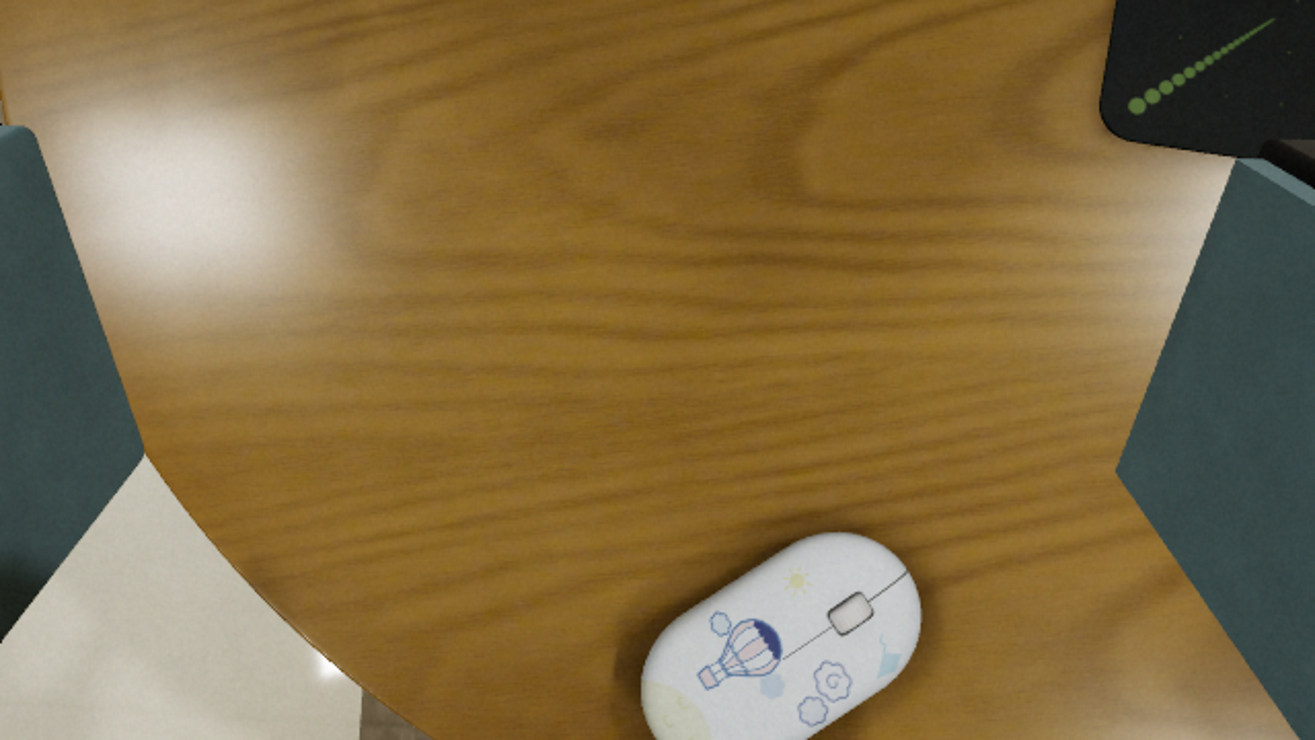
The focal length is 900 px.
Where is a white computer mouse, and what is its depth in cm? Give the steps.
Location: (820, 664)
Edge pixels: (734, 581), (827, 725)
Apparent size = √((827 − 734)² + (725 − 581)²) = 171 px
True size ≈ 5.9 cm
Distance from the camera = focal length × true size / apparent size = 900 × 5.9 / 171 = 31.1 cm
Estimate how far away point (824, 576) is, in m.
0.318
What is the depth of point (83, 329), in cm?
6.7
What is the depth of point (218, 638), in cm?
112.5
